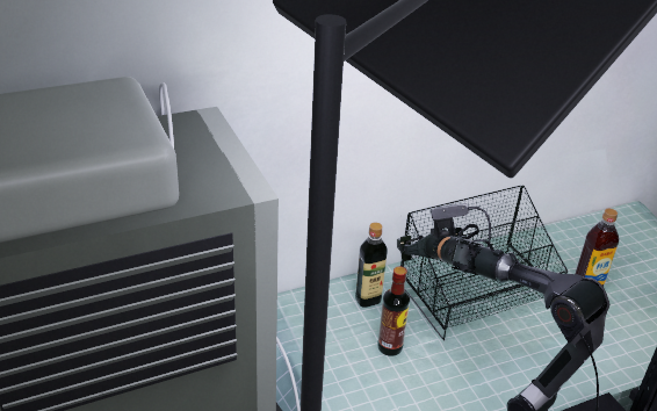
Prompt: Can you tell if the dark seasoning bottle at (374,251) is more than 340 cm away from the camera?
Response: No

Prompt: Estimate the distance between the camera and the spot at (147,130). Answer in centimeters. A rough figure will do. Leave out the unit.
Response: 120

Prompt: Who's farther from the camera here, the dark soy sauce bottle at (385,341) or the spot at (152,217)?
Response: dark soy sauce bottle at (385,341)

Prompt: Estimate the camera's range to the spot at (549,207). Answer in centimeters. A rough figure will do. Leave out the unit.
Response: 227

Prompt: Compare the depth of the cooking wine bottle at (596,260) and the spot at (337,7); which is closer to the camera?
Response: spot at (337,7)

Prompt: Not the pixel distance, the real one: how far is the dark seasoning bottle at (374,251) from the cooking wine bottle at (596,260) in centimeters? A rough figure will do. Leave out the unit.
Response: 59

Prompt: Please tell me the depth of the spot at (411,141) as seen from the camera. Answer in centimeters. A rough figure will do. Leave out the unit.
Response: 189

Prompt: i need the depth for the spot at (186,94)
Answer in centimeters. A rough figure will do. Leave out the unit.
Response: 157

